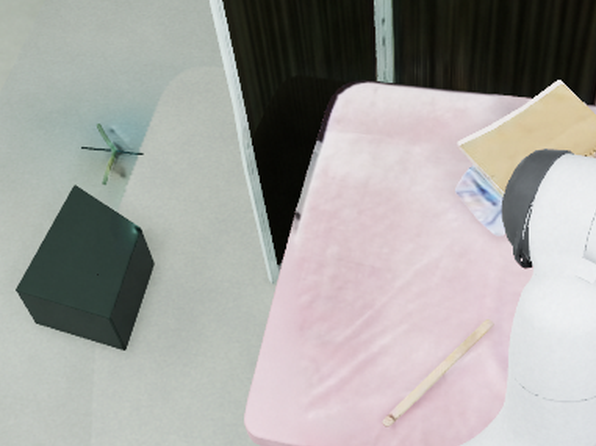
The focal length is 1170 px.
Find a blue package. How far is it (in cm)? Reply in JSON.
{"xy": [482, 199], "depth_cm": 182.3}
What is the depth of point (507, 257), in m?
1.842
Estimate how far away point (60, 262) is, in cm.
263.6
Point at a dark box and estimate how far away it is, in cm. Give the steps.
Location: (89, 299)
Opposite edges: (64, 331), (126, 219)
Size in pixels = √((126 − 64)² + (331 − 219)²) = 128 px
Actual size ≈ 29.9 cm
Distance from the camera = focal length × actual size / size in pixels = 1170 × 29.9 / 128 = 273.3 cm
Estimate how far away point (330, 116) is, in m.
2.021
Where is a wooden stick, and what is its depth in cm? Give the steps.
Location: (418, 390)
Opposite edges: (384, 425), (491, 320)
Size in pixels = √((491 − 384)² + (425 − 320)²) = 150 px
Actual size ≈ 23.7 cm
Distance from the camera = focal length × actual size / size in pixels = 1170 × 23.7 / 150 = 184.9 cm
